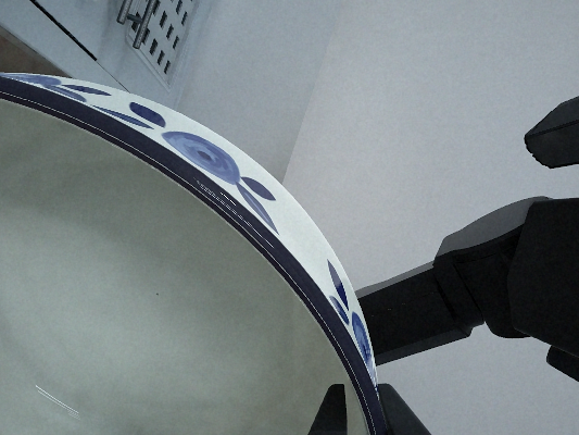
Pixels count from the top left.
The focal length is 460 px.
Is the point at column 300, row 258 nearer the camera than the point at column 488, row 57, or is it the reverse? Answer: point at column 300, row 258
Depth to the point at column 107, row 223, please. Use inches. Digits only. Answer: 6
The point at column 209, row 407 — depth, in inches? Digits only. Answer: 7
Please compute the straight-line distance between the point at column 300, row 258 and the point at column 546, row 421. Use inches. Digits only. Answer: 58
Guess how far the point at column 297, row 343 is from the lens. Use inches. Digits only. Answer: 6
Estimate the camera's range to the point at column 546, row 421. Use inches. Digits only. Answer: 49
does the point at column 563, row 29 exceed 29 inches in distance from the camera
(Y/N) Answer: Y
